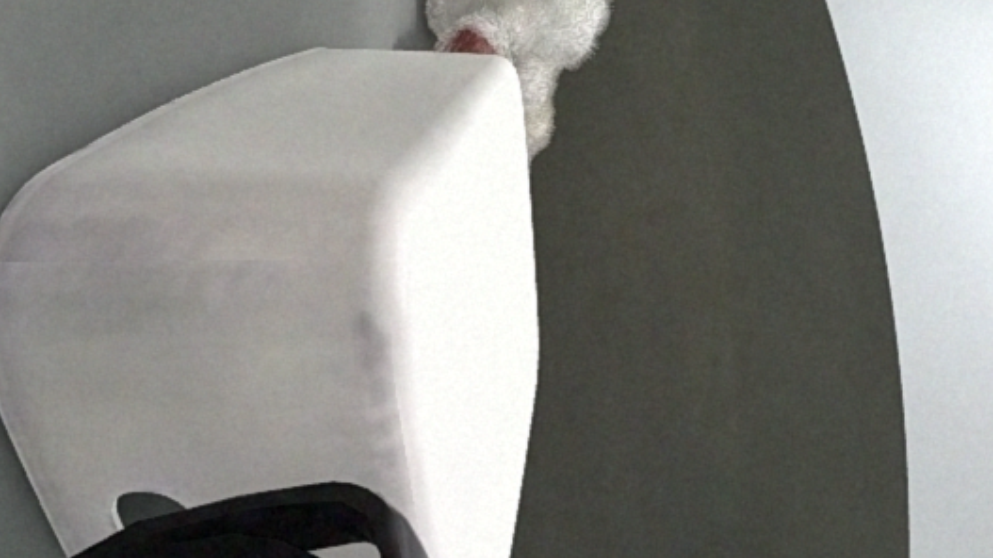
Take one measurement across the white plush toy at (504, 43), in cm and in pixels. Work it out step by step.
Physical span ≈ 12.3 cm
Edges: (425, 2), (561, 73)
Span in the image = √((561 − 425)² + (73 − 2)²) = 153 px
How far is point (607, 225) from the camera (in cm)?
88.3
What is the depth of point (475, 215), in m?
0.208
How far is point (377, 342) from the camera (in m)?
0.131
